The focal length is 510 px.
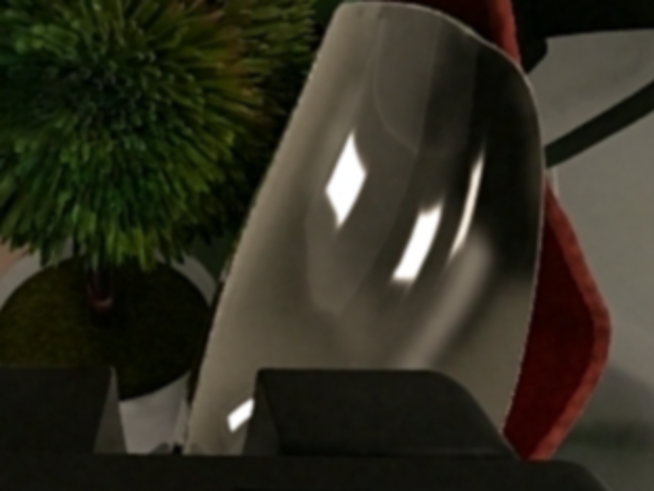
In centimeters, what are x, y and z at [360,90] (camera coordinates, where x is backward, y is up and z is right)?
(-14.0, 4.0, 0.5)

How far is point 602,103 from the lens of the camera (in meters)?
1.281

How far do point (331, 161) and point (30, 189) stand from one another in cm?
8.0

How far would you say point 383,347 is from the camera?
19.3 cm

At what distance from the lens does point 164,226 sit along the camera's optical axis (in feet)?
0.432

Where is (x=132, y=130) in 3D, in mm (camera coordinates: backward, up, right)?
(-110, 27, -46)

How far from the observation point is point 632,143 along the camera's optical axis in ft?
4.262

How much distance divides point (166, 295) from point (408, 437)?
0.181 metres

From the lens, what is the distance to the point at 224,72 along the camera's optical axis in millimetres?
106

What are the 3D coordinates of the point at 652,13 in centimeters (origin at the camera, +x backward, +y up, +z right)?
(-95.0, 34.6, 43.5)

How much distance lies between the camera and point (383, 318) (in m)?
0.187

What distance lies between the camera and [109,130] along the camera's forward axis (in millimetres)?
108

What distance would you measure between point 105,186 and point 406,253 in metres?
0.095

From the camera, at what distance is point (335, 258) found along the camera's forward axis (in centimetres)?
16.8

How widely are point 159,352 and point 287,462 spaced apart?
0.529 feet

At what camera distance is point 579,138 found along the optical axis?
90.7cm
